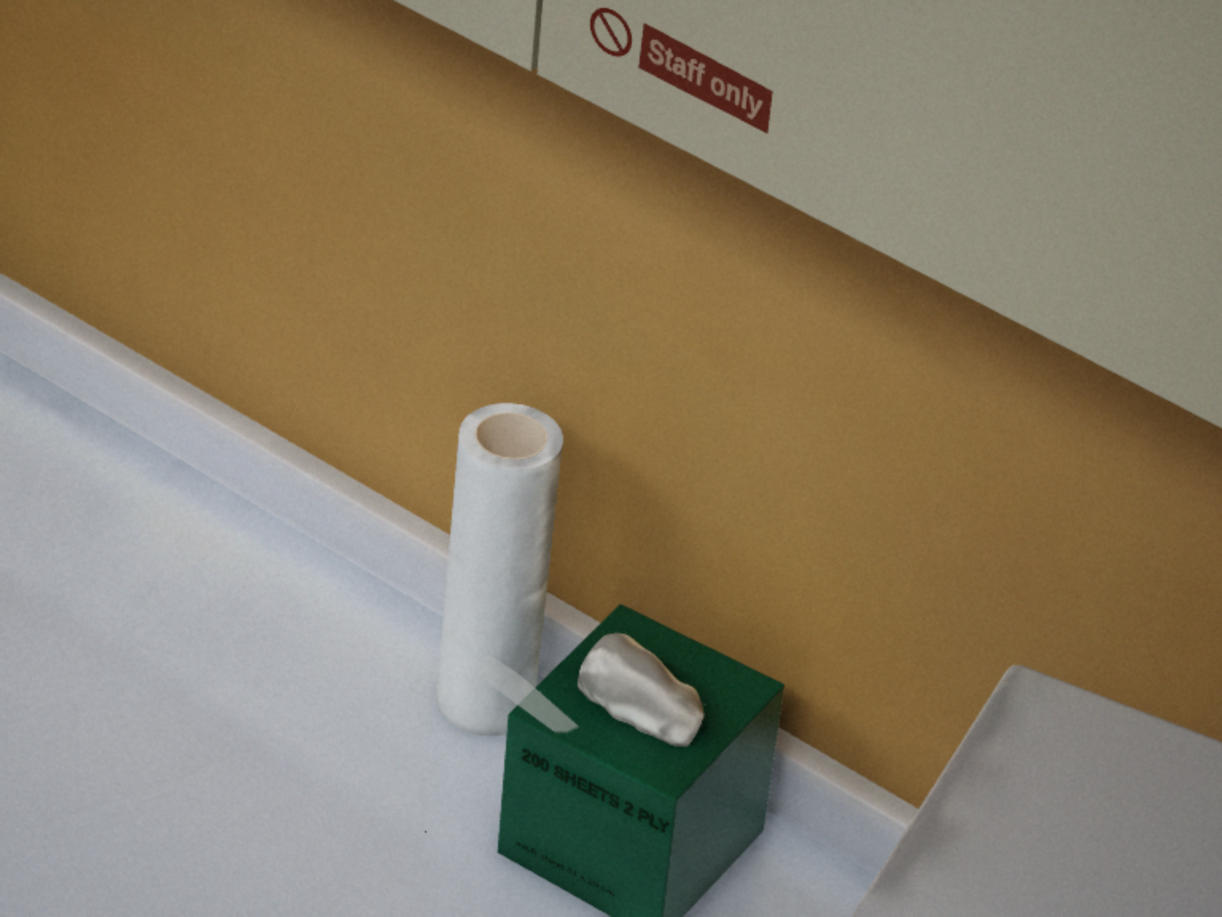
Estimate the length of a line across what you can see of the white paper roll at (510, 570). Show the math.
Real size: about 5.9 cm
Endpoints: (447, 565), (548, 573)
Apparent size = sqrt((548 - 447)^2 + (573 - 565)^2) = 101 px
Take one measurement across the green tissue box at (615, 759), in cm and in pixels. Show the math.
Real size: about 16.1 cm
Endpoints: (555, 884), (678, 632)
Apparent size = sqrt((678 - 555)^2 + (884 - 632)^2) = 280 px
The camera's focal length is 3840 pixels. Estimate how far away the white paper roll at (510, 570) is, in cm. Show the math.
Depth = focal length * real size / apparent size = 3840 * 5.9 / 101 = 224.3 cm
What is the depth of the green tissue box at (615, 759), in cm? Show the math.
Depth = focal length * real size / apparent size = 3840 * 16.1 / 280 = 220.8 cm
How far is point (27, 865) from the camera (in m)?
2.19
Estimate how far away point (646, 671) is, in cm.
214.4
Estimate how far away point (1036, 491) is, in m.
2.03
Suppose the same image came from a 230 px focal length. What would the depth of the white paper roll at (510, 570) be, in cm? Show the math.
Depth = focal length * real size / apparent size = 230 * 5.9 / 101 = 13.4 cm
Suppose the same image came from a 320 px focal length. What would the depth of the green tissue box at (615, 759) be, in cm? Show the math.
Depth = focal length * real size / apparent size = 320 * 16.1 / 280 = 18.4 cm
